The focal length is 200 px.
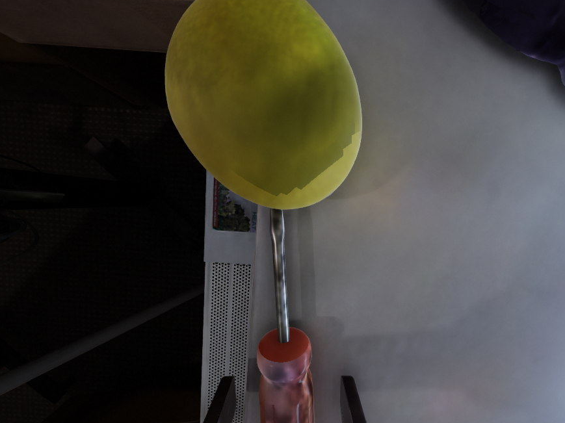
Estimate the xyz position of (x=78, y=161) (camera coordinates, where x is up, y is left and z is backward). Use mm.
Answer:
(219, 895, -960)

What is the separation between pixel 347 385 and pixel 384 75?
0.550 ft

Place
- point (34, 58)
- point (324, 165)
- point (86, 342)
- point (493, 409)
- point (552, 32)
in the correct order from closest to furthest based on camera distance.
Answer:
1. point (324, 165)
2. point (552, 32)
3. point (493, 409)
4. point (86, 342)
5. point (34, 58)

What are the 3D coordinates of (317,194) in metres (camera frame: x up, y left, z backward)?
(0.006, -0.013, -0.069)

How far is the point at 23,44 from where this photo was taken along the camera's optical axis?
567 mm

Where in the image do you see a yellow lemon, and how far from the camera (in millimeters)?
(285, 150), 56 millimeters

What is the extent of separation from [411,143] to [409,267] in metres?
0.071

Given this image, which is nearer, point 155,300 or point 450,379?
point 450,379

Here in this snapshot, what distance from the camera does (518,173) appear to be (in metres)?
0.102

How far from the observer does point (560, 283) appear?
0.335 ft

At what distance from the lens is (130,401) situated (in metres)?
0.779

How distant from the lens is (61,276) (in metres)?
0.997

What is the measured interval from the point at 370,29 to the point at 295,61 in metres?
0.092

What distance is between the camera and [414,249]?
108 millimetres

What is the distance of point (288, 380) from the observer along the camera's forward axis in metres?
0.086

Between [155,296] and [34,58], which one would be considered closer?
[34,58]

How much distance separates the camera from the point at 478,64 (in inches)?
4.01

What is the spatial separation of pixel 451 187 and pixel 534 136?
0.179 ft
